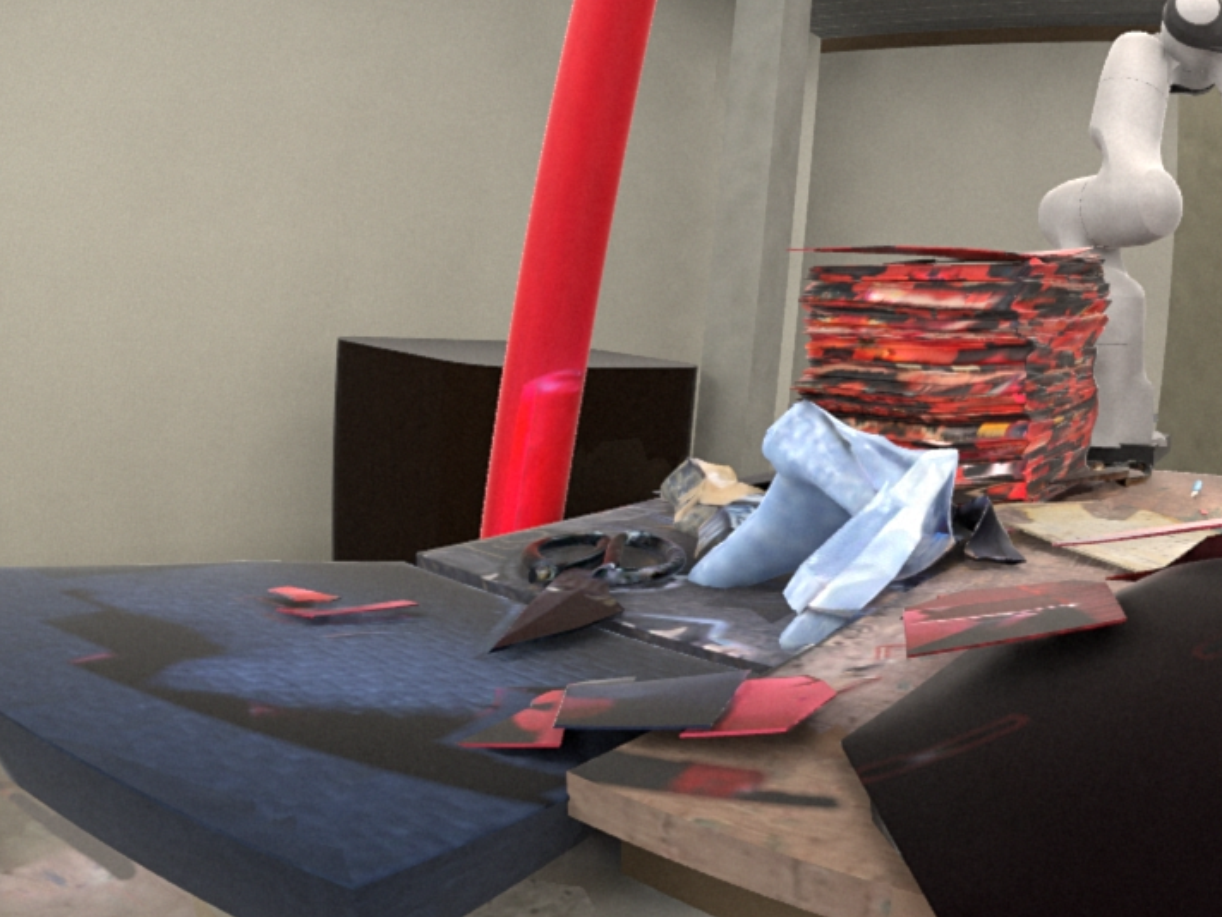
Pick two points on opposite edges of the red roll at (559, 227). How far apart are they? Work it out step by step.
Real span ~ 7.7 cm
Endpoints: (528, 222), (609, 237)
Span in pixels = sqrt((609 - 528)**2 + (237 - 222)**2) = 82 px
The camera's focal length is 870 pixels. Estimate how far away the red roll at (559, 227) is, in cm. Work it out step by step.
Depth = focal length * real span / span in pixels = 870 * 7.7 / 82 = 81.7 cm
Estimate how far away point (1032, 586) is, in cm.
36.0
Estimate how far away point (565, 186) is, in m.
0.778
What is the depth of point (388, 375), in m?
1.714
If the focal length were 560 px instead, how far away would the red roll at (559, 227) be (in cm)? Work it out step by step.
Depth = focal length * real span / span in pixels = 560 * 7.7 / 82 = 52.6 cm
